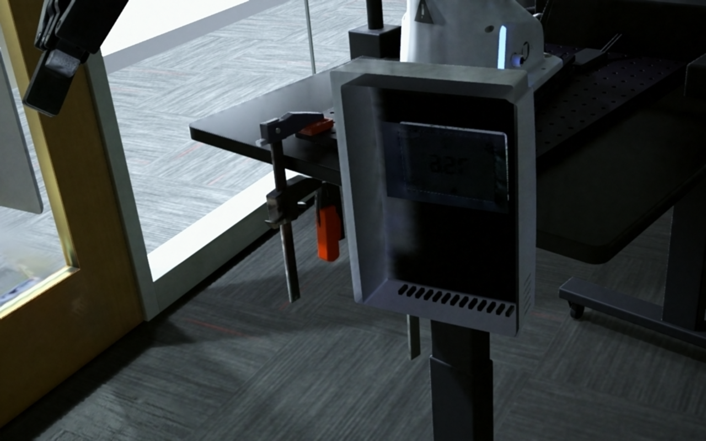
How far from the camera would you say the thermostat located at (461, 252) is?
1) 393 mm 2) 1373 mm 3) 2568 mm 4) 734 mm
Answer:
1
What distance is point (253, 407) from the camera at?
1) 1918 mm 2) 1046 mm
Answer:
1
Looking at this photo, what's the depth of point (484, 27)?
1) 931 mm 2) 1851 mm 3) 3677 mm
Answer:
1
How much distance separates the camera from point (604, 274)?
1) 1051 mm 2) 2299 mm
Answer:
2
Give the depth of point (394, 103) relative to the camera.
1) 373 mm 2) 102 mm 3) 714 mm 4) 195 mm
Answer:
1
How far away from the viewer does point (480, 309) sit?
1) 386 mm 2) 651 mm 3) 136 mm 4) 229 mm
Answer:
1
